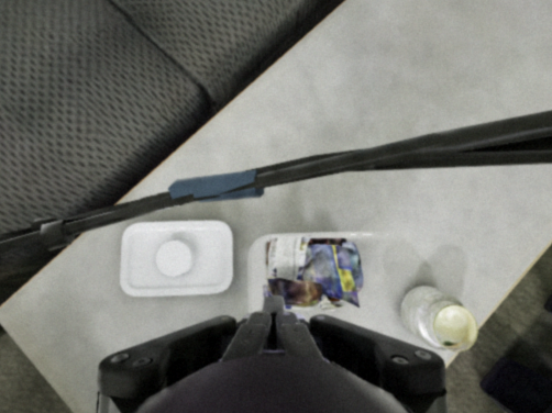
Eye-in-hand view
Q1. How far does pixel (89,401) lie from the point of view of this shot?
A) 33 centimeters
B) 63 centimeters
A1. A

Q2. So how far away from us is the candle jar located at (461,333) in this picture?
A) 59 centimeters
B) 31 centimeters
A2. B

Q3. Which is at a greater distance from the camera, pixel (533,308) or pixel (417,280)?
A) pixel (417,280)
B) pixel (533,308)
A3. B

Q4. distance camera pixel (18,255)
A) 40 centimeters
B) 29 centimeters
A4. A

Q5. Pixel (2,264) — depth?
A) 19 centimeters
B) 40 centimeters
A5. B

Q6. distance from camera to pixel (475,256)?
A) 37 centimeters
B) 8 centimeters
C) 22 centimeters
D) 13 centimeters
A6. A

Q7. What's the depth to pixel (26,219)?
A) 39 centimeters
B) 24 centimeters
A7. A

